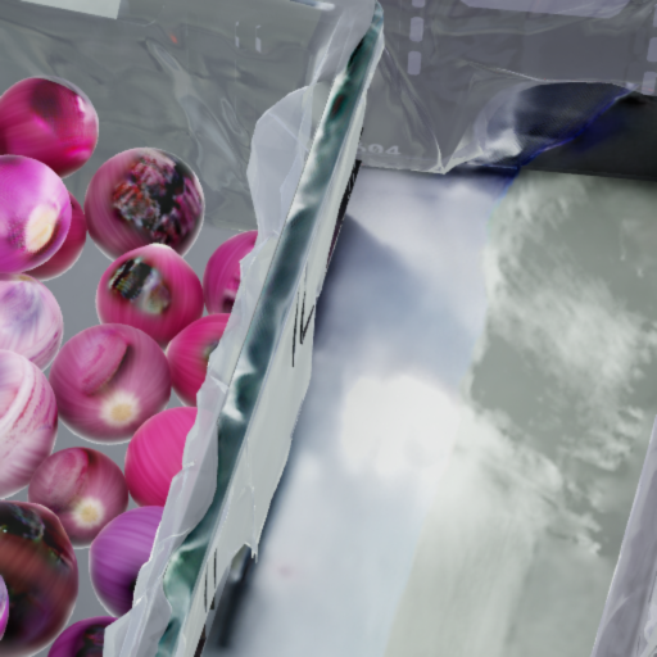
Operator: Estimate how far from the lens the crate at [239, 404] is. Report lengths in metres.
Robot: 1.44 meters
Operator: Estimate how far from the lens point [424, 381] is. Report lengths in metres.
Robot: 1.73 meters
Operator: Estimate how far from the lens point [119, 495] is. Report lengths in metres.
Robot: 1.59 meters
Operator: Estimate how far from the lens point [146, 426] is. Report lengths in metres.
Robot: 1.60 meters
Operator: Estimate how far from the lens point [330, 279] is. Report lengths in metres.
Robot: 1.78 meters
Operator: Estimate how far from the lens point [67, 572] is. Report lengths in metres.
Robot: 1.53 meters
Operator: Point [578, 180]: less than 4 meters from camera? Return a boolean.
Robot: true
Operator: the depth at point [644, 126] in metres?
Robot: 1.80 meters
